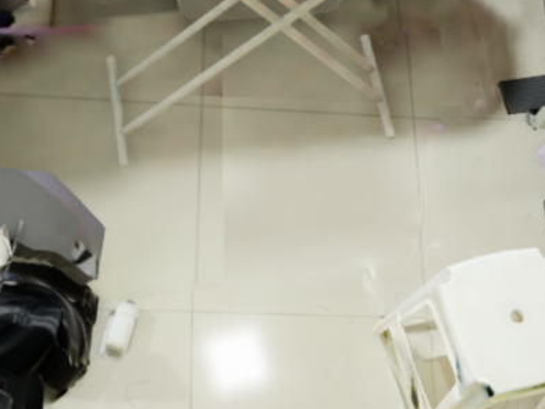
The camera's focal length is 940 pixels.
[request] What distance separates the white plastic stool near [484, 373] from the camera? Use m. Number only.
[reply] 1.92
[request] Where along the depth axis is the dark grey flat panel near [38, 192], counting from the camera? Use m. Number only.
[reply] 2.12
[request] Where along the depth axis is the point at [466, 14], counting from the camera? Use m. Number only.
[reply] 2.85
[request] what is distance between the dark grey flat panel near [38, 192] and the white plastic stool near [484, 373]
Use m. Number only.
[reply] 1.05
